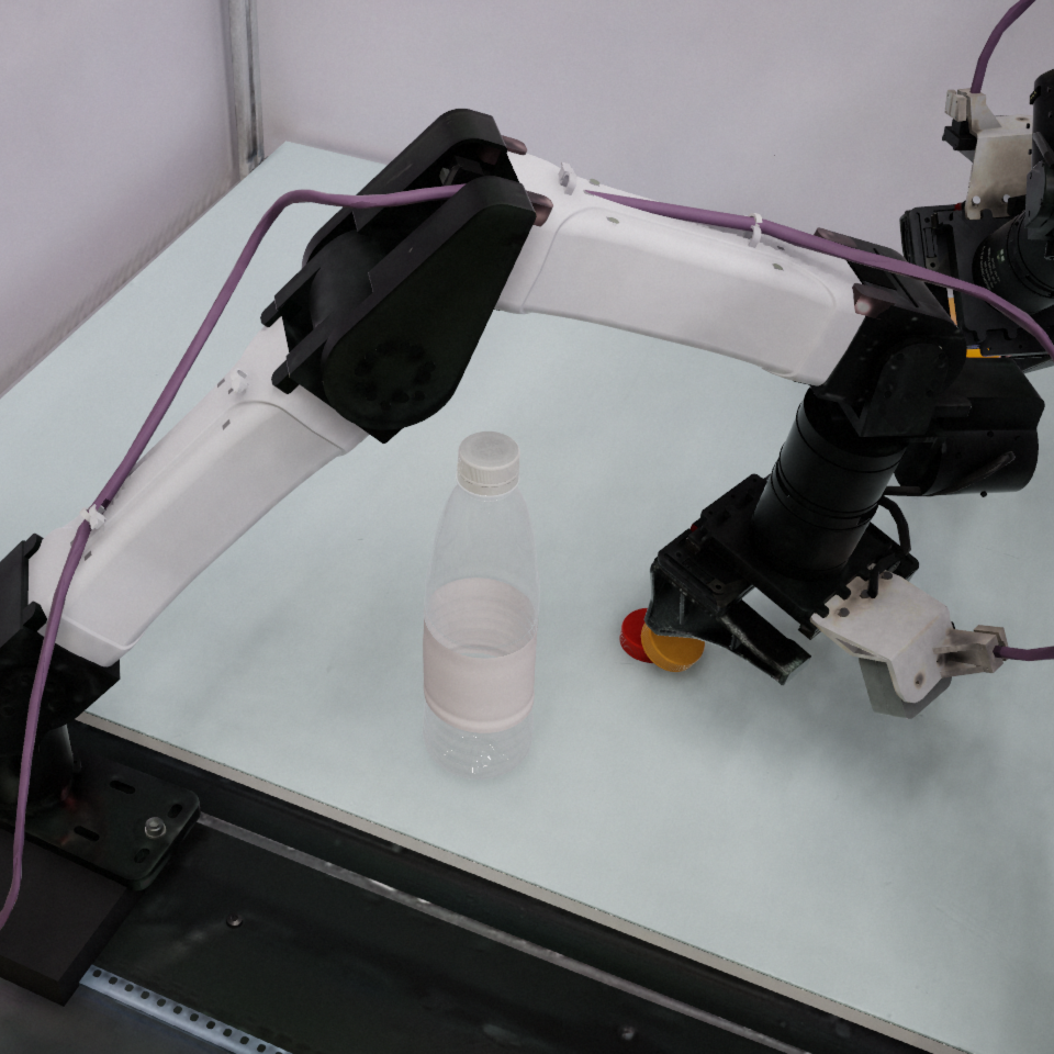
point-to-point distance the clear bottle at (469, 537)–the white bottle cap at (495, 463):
4 centimeters
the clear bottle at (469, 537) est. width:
6 centimeters
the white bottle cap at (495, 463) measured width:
3 centimeters
